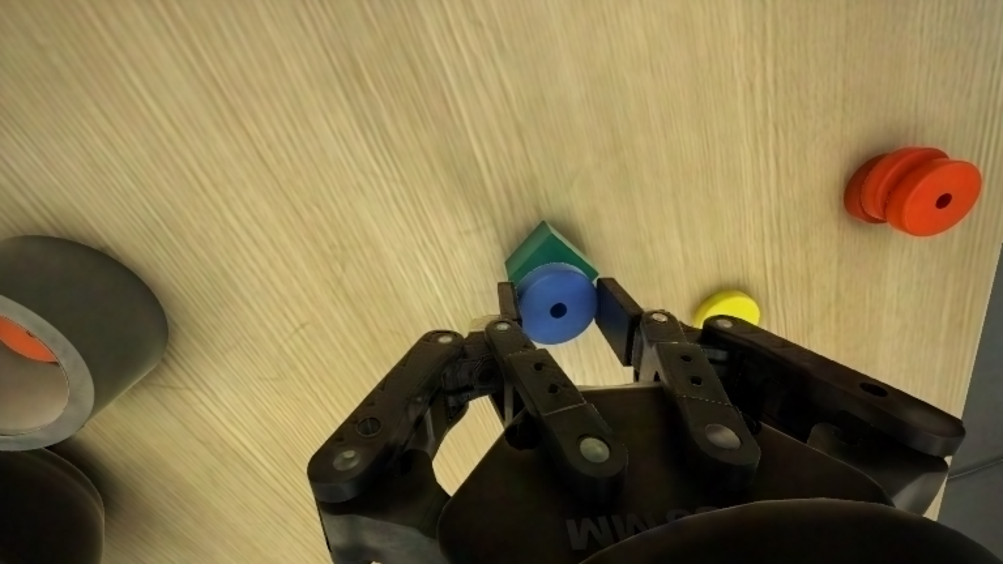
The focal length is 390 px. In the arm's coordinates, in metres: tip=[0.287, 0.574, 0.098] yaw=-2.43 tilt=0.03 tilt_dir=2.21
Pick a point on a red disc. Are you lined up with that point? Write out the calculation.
Red disc: pixel (870, 195)
Spot straight below the gripper: (544, 276)
Gap right in the image ≈ 0.166 m
Gap up in the image ≈ 0.032 m
Image right, in the arm's axes = (cos(yaw), sin(yaw)) = (cos(-2.43), sin(-2.43)) = (-0.757, -0.653)
Image up, in the arm's axes = (-sin(yaw), cos(yaw)) = (0.653, -0.757)
Move = gap right · image right + gap up · image up = 0.166 · (-0.757, -0.653) + 0.032 · (0.653, -0.757) = (-0.105, -0.133) m
Goal = tip + move = (0.287, 0.574) + (-0.105, -0.133) = (0.182, 0.441) m
Distance to move = √((-0.105)² + (-0.133)²) = 0.169 m
Lined up (within 0.02 m)? 0.169 ≥ 0.02, so no
